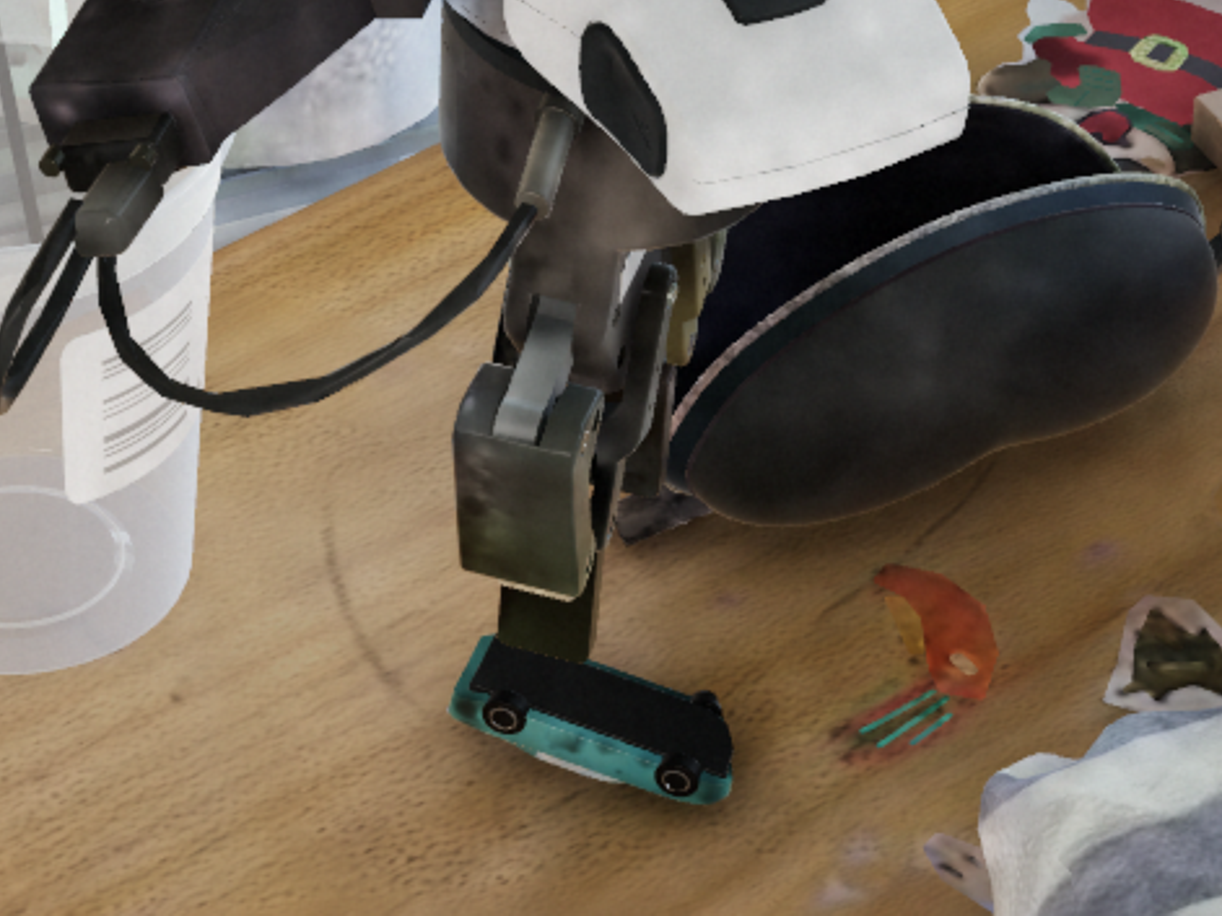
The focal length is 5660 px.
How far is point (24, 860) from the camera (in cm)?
130.2
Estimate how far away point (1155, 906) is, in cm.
121.1
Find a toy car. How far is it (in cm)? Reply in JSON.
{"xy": [579, 720], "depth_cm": 131.6}
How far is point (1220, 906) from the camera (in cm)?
120.8
